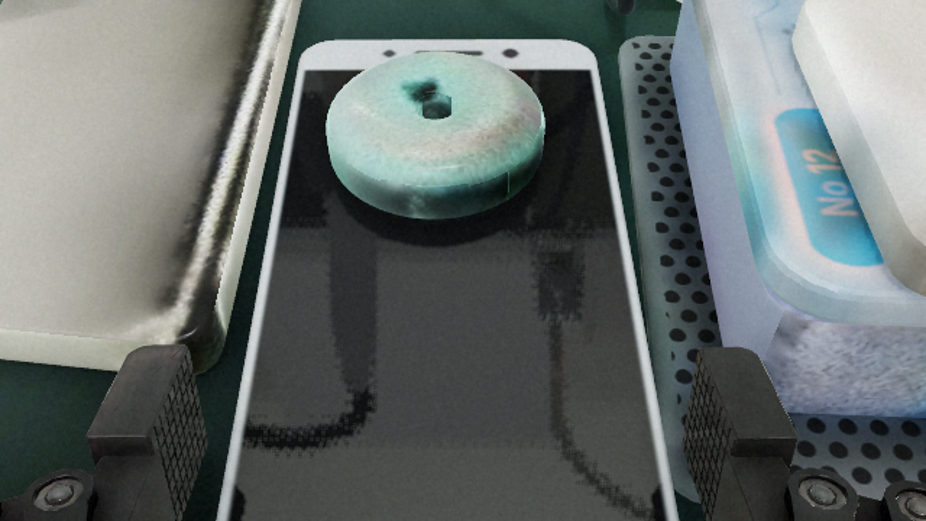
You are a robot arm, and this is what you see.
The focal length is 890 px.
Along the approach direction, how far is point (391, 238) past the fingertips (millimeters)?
Depth-wise, along the approach, point (391, 238) lies in front of the fingers by 47 mm.
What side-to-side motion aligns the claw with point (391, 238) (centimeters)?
To be in line with point (391, 238), the fingertips should slide 1.1 cm left.
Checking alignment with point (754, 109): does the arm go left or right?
Point (754, 109) is positioned to the gripper's right.
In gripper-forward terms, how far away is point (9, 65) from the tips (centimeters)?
Only counting the approach direction, point (9, 65) is forward of the fingertip plane by 9.5 cm.
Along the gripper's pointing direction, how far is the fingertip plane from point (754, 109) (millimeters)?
The along-axis distance from the fingertips to point (754, 109) works out to 45 mm.
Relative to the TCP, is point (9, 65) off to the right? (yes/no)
No.
